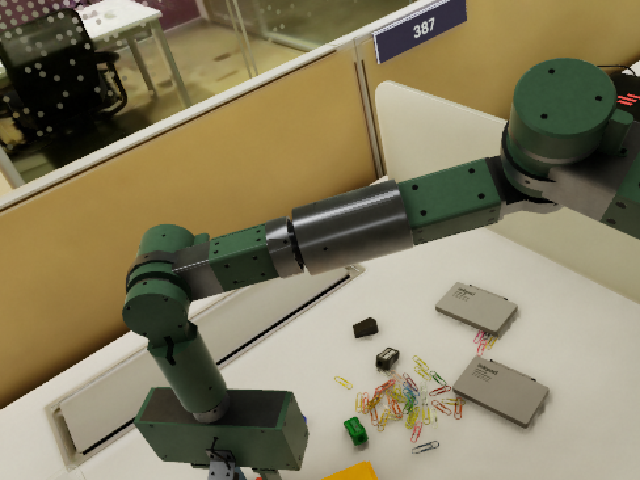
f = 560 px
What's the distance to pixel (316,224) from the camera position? Pixel (316,224) sits about 44.5 centimetres away.
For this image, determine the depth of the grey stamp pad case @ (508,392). Approximately 65.4 centimetres.
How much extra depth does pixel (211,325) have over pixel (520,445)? I'd say 26.2 centimetres.
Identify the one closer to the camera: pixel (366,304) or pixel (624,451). Pixel (624,451) is nearer the lens.
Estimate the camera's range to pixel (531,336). It's about 72.4 centimetres away.
